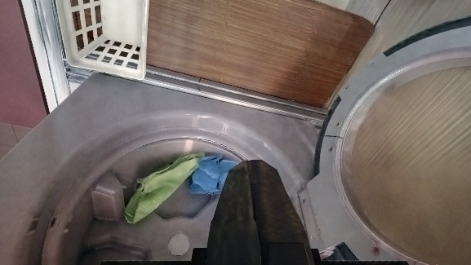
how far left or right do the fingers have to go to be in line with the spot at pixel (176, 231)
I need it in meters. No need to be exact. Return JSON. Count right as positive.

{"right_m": -0.09}

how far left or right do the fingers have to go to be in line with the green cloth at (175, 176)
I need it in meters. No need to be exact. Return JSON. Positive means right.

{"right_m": -0.10}

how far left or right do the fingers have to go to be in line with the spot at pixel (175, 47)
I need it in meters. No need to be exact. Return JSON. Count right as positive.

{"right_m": -0.11}

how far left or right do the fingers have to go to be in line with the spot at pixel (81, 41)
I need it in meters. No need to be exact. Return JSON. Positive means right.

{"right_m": -0.25}

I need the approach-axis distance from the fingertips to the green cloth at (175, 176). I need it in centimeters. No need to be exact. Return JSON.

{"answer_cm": 14}

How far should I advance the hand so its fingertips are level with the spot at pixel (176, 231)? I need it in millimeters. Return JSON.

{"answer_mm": 86}

